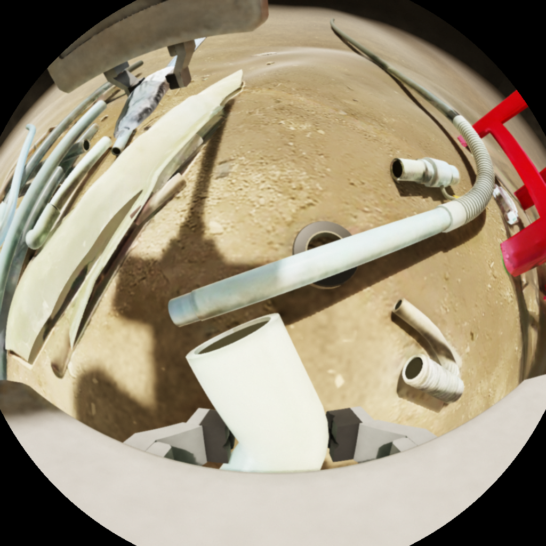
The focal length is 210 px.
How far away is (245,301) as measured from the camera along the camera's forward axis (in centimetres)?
17.3

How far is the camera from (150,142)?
0.242 metres

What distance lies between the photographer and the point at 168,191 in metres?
0.240

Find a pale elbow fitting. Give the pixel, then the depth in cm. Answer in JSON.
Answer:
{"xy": [259, 371], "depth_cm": 5.2}

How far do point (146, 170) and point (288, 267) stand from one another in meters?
0.258

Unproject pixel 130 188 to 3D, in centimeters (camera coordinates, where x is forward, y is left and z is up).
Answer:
(23.6, 20.4, 12.1)

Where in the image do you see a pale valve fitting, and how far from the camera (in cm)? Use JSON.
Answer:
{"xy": [438, 170], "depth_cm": 19.5}

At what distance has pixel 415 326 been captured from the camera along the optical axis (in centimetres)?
18.4

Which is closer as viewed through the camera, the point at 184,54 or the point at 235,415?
the point at 235,415

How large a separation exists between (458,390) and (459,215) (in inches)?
8.32

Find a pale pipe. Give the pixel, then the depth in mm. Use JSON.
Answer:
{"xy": [72, 182], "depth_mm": 226}

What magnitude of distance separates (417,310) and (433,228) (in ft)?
0.300

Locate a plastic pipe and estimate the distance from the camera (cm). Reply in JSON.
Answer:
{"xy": [406, 232], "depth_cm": 17.7}

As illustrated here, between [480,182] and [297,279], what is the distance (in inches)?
12.88

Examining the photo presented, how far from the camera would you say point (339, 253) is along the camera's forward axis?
173 millimetres

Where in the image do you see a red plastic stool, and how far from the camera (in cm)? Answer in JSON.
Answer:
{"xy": [507, 249], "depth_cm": 19.6}

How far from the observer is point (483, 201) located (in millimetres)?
175

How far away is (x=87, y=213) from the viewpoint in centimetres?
20.9

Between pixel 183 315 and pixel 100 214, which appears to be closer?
pixel 183 315

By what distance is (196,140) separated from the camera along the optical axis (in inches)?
9.82

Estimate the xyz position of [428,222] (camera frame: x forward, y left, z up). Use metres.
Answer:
(0.178, -0.168, 0.054)

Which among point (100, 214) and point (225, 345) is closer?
point (225, 345)
